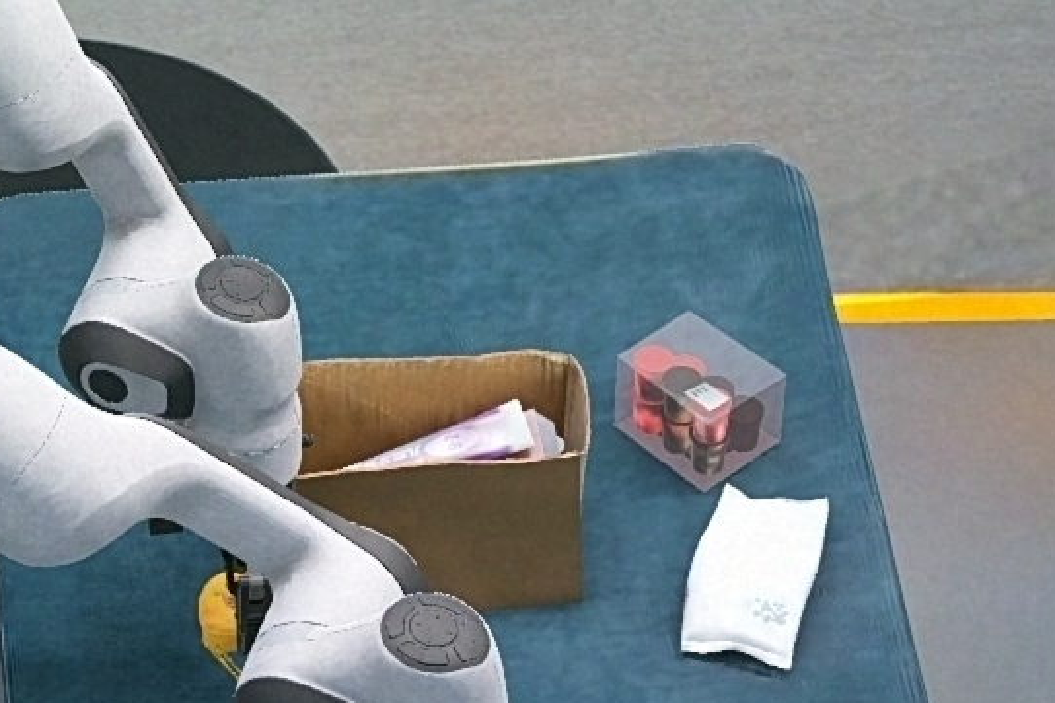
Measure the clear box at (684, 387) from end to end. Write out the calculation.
Real size ≈ 13.9 cm
Edge pixels: (631, 348), (766, 449)
Size in pixels = sqrt((766 - 631)^2 + (449 - 348)^2) = 169 px
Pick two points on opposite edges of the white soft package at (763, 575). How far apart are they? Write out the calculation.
Real size ≈ 9.7 cm
Edge pixels: (691, 563), (811, 584)
Size in pixels = sqrt((811 - 691)^2 + (584 - 563)^2) = 122 px
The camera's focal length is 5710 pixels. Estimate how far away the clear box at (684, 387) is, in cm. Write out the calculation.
Distance from the camera = focal length * real size / size in pixels = 5710 * 13.9 / 169 = 469.6 cm
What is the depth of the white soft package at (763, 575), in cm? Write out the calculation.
Distance from the camera = focal length * real size / size in pixels = 5710 * 9.7 / 122 = 454.0 cm
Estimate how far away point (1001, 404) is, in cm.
579.0
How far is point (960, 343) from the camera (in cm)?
586.0
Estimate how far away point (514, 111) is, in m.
6.148
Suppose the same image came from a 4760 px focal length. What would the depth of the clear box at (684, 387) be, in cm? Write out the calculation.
Distance from the camera = focal length * real size / size in pixels = 4760 * 13.9 / 169 = 391.5 cm
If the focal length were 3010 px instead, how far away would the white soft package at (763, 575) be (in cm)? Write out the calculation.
Distance from the camera = focal length * real size / size in pixels = 3010 * 9.7 / 122 = 239.3 cm
